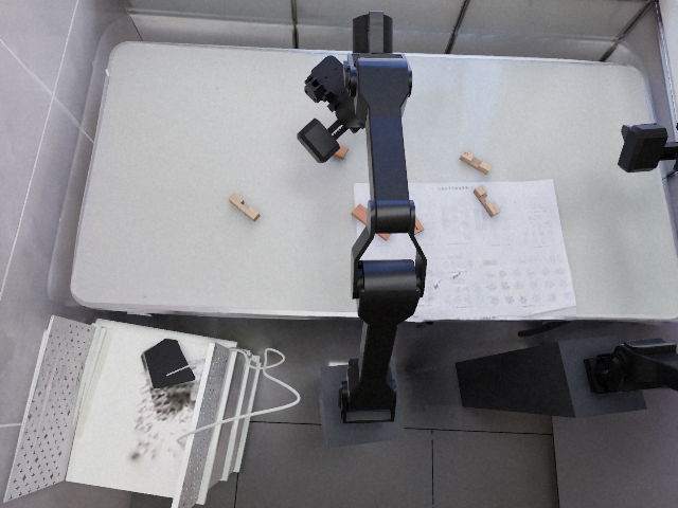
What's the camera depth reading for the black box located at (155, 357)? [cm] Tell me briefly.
Somewhere near 105.9 centimeters.

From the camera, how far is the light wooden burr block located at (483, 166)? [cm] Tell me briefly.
Looks like 97.9 centimeters.

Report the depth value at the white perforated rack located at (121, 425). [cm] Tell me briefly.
Somewhere near 102.7 centimeters.

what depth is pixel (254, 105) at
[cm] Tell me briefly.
Roughly 101.2 centimeters.

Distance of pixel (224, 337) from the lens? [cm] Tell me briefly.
155.2 centimeters.

